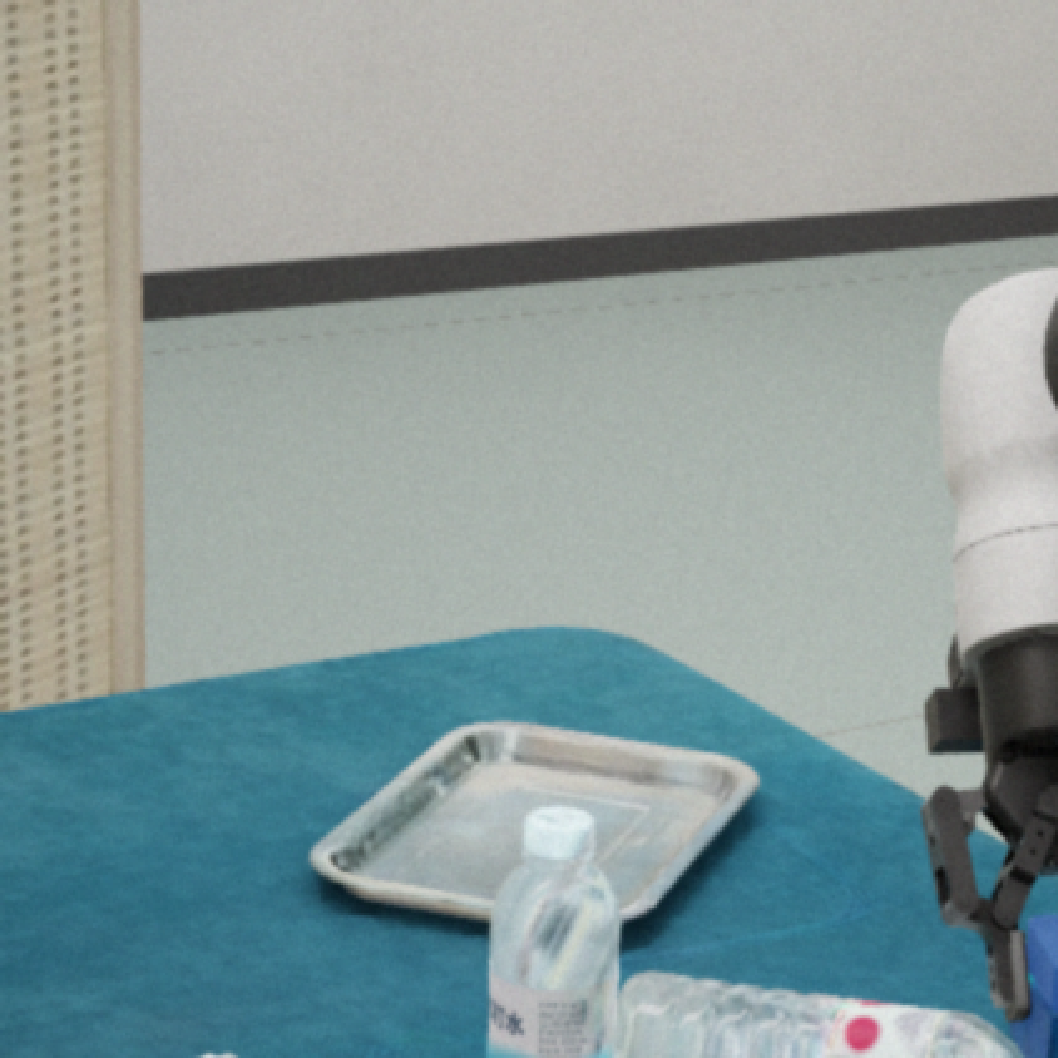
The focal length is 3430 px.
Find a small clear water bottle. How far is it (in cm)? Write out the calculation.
Pixel: (545, 994)
Endpoints: (489, 1015), (616, 1020)
Size in the image = √((616 − 489)² + (1020 − 1015)²) = 127 px
Actual size ≈ 5.5 cm
Distance = focal length × actual size / size in the image = 3430 × 5.5 / 127 = 148.5 cm
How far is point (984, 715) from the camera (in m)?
1.56
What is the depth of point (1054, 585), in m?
1.54
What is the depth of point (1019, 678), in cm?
153.8
